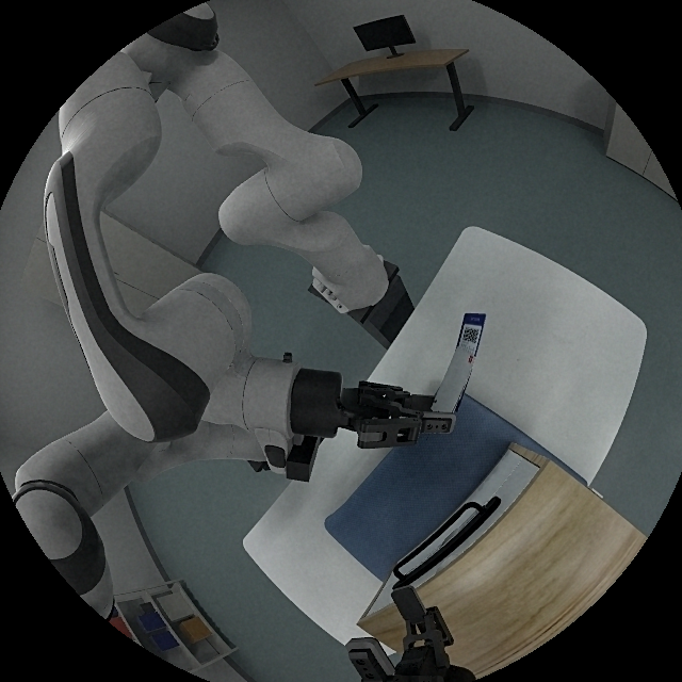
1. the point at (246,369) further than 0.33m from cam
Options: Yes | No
No
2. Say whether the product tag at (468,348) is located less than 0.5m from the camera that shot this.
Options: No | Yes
Yes
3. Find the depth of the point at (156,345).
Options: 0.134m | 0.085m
0.134m
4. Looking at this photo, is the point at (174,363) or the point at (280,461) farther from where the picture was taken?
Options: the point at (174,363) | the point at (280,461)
the point at (280,461)
